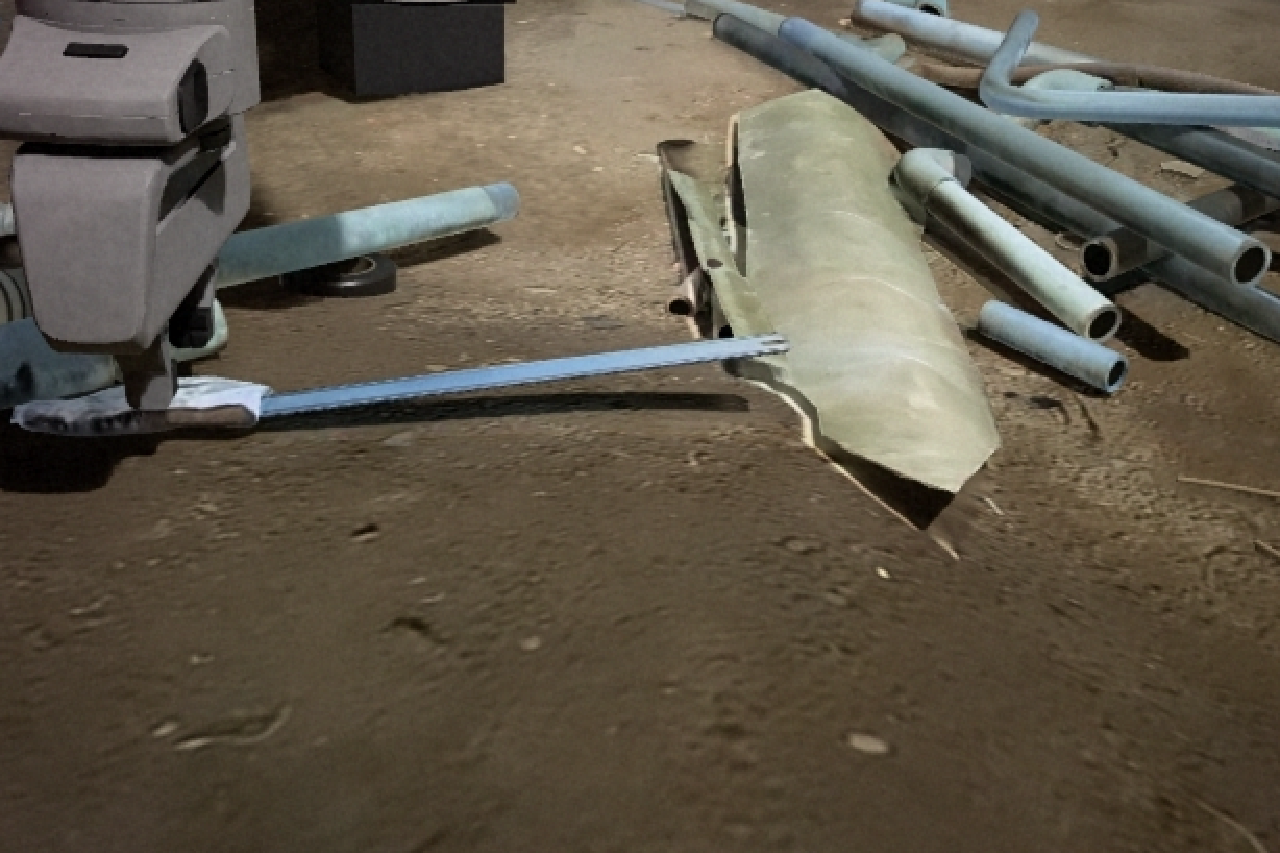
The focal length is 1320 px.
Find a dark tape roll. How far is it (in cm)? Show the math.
Pixel: (322, 278)
Endpoints: (283, 285), (395, 271)
Apparent size = √((395 − 283)² + (285 − 271)²) = 113 px
True size ≈ 6.6 cm
Depth = focal length × true size ÷ apparent size = 1320 × 6.6 ÷ 113 = 77.1 cm
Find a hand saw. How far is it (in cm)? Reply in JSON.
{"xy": [188, 401], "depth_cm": 59.0}
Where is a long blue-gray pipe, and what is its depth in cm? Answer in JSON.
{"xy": [1174, 236], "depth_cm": 81.6}
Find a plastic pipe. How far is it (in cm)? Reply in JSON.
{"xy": [292, 251], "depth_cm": 78.6}
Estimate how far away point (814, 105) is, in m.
1.135
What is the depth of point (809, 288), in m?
0.835
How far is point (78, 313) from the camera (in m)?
0.475
